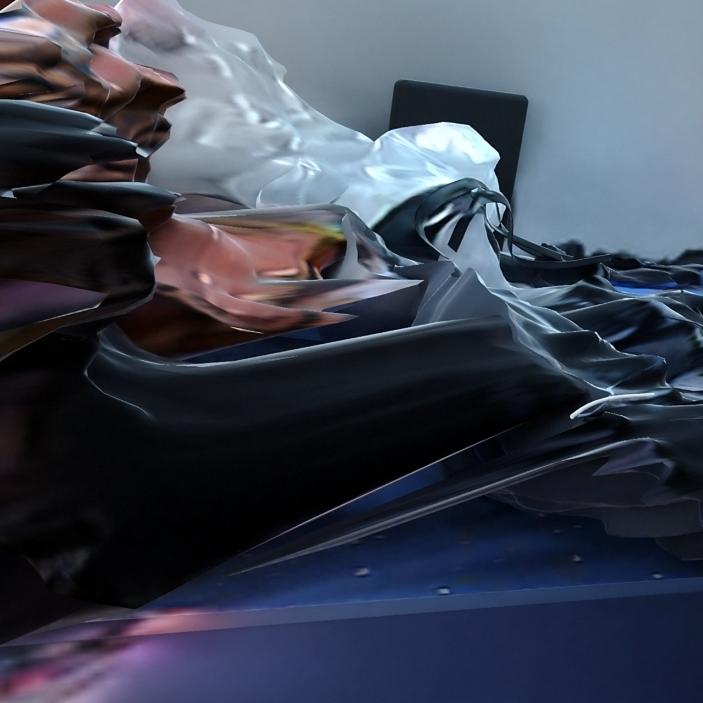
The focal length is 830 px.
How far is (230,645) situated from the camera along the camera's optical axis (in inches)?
18.55

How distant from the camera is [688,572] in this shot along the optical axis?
55.2 centimetres

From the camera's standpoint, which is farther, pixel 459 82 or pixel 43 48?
pixel 459 82

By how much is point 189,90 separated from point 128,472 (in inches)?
24.83

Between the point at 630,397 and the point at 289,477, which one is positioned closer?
the point at 289,477

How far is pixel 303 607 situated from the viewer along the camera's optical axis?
477 millimetres

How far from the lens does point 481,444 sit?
1.947ft

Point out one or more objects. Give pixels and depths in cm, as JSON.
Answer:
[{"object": "black strips", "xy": [620, 273], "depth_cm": 144.8}]

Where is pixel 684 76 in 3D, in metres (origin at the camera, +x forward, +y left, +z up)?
(1.409, -0.568, 0.469)

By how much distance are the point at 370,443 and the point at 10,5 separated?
0.489 meters

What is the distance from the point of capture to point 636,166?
56.75 inches

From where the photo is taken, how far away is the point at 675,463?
1.431 ft

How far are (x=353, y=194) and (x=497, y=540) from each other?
20.27 inches

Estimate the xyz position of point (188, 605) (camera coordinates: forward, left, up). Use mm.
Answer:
(466, 92, -143)

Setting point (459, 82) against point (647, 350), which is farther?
point (459, 82)

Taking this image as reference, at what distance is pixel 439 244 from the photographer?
939mm

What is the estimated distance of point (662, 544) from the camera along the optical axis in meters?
0.562

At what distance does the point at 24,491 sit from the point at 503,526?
32.2 centimetres
